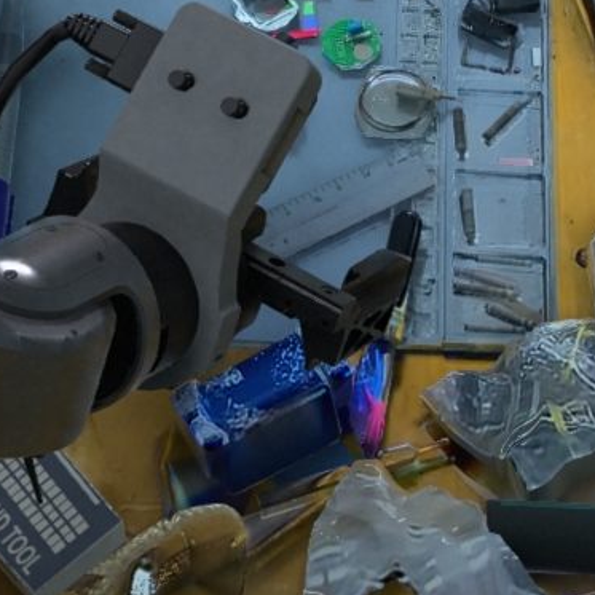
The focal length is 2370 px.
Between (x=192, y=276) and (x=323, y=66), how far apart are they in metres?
0.279

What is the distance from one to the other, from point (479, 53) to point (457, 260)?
102 millimetres

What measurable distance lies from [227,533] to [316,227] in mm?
146

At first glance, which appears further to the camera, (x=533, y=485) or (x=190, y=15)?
(x=533, y=485)

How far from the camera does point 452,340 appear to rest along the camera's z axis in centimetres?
92.7

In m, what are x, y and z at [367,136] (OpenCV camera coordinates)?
(0.029, -0.066, 0.973)

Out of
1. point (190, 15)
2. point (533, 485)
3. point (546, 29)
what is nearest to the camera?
point (190, 15)

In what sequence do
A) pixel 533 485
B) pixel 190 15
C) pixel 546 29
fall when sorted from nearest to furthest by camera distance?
pixel 190 15
pixel 533 485
pixel 546 29

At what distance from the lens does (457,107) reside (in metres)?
0.977

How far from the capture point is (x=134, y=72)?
29.09 inches

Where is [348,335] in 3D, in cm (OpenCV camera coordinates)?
(1.7, 1.2, 77.3)

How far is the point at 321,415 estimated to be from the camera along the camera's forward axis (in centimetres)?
89.7

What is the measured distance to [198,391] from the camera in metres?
0.895

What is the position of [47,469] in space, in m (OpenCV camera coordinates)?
(-0.093, 0.064, 0.881)

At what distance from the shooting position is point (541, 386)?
89.8cm

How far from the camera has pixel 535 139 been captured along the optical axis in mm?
975

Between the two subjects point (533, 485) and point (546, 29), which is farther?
point (546, 29)

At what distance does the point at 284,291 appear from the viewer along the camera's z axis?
2.462 feet

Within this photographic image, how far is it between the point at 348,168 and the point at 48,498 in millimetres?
194

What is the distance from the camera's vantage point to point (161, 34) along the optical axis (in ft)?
2.424

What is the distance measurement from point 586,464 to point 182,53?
0.257 metres
